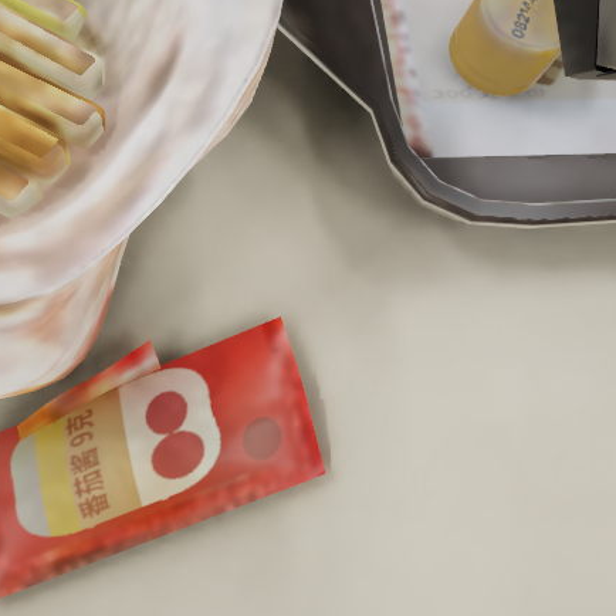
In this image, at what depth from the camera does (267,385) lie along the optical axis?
0.12m

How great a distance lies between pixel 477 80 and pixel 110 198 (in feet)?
0.38

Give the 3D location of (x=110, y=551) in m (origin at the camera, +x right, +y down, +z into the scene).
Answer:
(-0.045, 0.055, 0.105)

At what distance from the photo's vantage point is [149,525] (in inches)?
4.22

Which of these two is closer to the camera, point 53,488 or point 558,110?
point 53,488

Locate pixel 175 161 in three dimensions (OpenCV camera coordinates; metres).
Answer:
(-0.027, -0.029, 0.099)

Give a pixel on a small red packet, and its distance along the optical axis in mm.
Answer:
(70,491), 102 mm

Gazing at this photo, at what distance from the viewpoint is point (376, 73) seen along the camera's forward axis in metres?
0.14

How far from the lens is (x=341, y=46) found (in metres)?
0.14

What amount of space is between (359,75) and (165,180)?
0.07 meters

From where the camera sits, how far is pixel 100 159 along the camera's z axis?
10.9 cm

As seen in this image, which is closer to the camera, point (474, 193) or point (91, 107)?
point (91, 107)

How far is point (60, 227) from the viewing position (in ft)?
0.31

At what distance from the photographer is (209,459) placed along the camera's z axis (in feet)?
0.36

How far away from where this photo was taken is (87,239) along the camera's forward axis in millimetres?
95

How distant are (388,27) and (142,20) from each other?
0.09 m

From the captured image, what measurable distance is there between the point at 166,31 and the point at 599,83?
0.449 ft
